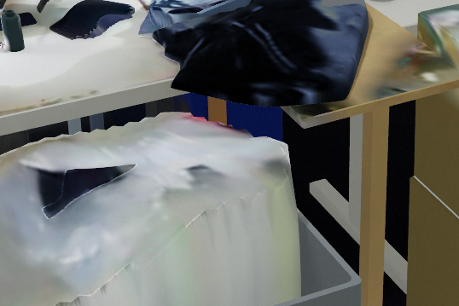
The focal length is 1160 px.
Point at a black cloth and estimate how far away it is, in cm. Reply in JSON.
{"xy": [307, 60], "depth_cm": 222.7}
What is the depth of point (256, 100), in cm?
213.2
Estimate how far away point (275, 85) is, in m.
2.163
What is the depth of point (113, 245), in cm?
183.3
